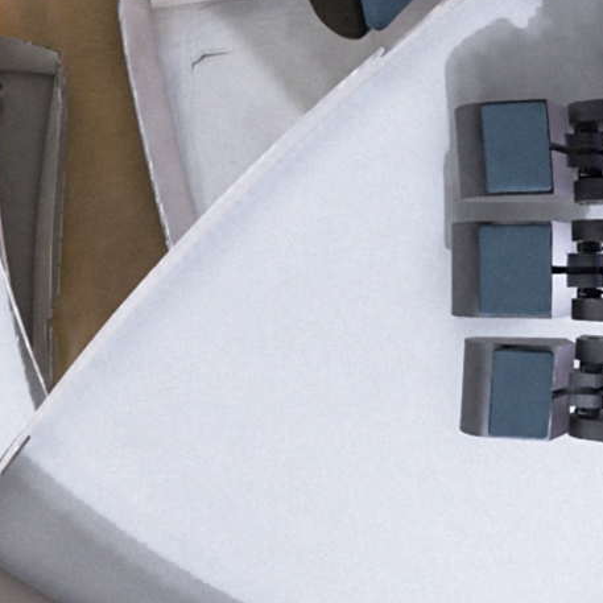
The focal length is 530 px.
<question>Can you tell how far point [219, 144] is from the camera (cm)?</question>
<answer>37.9 cm</answer>
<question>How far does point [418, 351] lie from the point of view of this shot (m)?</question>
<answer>0.157 m</answer>
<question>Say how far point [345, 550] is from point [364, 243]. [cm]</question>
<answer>10.0 cm</answer>
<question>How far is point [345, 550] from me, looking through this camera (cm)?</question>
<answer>16.0 cm</answer>
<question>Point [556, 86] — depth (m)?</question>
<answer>0.162 m</answer>
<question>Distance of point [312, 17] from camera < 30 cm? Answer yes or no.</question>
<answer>No</answer>
